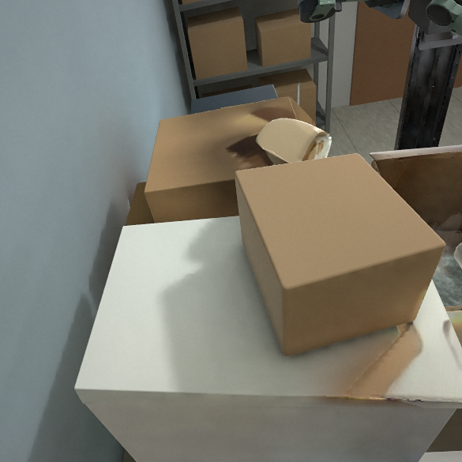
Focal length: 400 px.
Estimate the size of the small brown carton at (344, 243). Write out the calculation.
Real size ≈ 19.8 cm
Edges: (320, 158), (369, 333)
Size in pixels = √((369 − 320)² + (333 − 158)²) = 182 px
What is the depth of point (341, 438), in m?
0.484
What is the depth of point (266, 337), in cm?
45.1
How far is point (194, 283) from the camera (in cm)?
52.6
